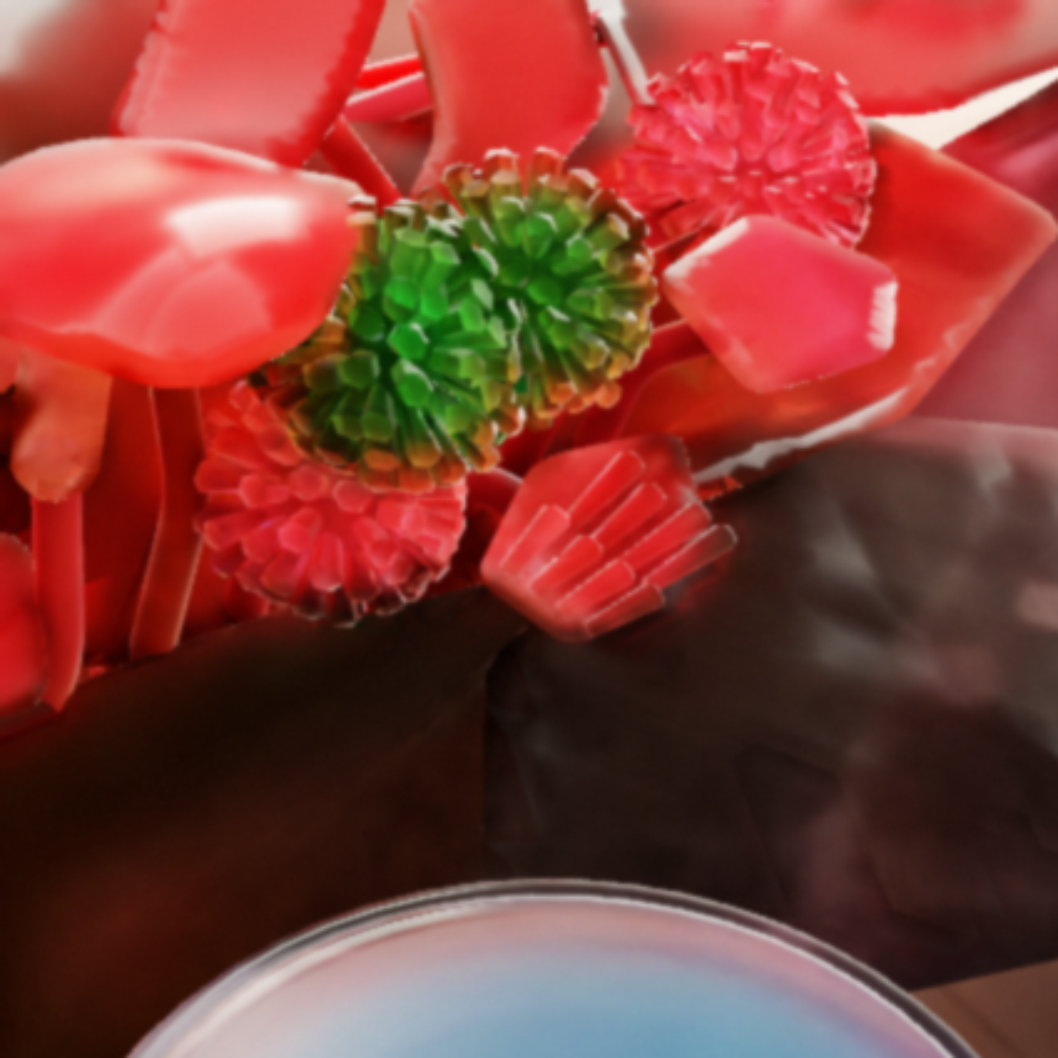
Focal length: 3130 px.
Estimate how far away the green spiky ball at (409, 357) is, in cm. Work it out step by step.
Actual size ≈ 6.8 cm
Endpoints: (343, 472), (472, 249)
Size in pixels = sqrt((472 - 343)^2 + (472 - 249)^2) = 258 px
Depth = focal length * actual size / size in pixels = 3130 * 6.8 / 258 = 82.5 cm
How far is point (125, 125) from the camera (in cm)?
89.6
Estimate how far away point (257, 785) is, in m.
0.964
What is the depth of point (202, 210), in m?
0.801
